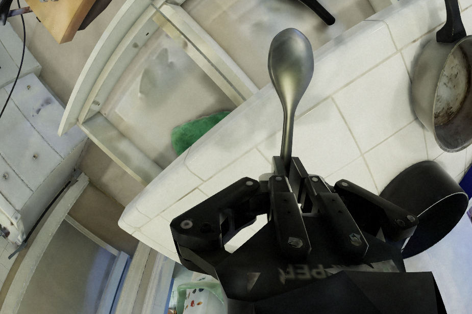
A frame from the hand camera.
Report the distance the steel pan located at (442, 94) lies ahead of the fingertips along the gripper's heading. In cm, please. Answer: 6.6 cm
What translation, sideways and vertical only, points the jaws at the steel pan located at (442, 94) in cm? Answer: right 25.1 cm and up 8.4 cm
